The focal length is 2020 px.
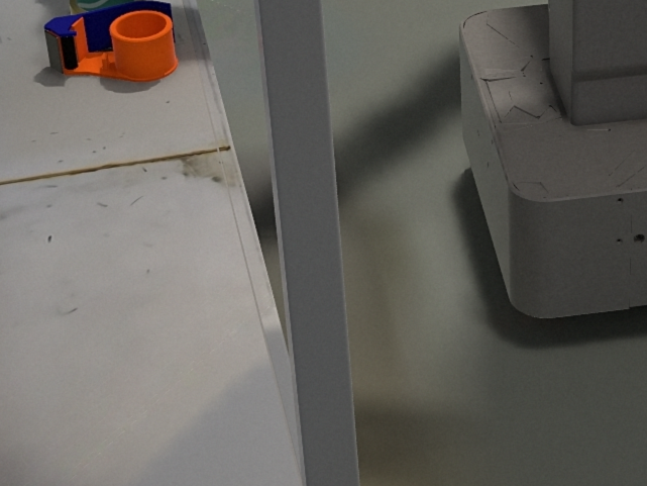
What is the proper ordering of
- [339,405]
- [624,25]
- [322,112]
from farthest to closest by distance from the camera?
1. [624,25]
2. [339,405]
3. [322,112]

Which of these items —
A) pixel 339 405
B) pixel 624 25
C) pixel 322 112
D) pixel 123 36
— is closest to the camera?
pixel 322 112

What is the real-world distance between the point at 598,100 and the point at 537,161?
127 mm

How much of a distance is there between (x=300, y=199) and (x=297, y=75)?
0.315 ft

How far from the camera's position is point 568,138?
2638mm

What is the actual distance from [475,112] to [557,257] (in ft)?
1.035

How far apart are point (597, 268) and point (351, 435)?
1.172 metres

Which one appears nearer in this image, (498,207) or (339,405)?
(339,405)

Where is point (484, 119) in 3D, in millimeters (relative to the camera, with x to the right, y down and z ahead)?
(218, -166, 2716)

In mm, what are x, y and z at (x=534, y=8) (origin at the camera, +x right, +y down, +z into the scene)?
(308, -342, 2927)

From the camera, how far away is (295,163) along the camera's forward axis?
133.4 cm

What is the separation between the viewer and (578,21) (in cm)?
256.4

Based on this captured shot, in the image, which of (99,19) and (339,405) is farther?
(99,19)

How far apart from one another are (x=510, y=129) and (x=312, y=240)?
1.330 metres

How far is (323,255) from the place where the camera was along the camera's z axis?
1.381 meters

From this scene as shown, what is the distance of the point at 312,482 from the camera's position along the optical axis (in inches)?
58.95

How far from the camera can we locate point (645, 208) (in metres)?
2.549

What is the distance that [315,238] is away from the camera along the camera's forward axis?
137.2cm

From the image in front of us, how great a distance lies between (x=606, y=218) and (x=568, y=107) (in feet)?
0.645

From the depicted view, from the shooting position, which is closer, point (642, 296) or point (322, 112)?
point (322, 112)

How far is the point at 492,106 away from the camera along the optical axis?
8.921 feet

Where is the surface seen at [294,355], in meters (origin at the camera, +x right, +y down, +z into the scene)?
(-0.021, 0.079, 1.428)

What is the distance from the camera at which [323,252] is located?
4.526ft
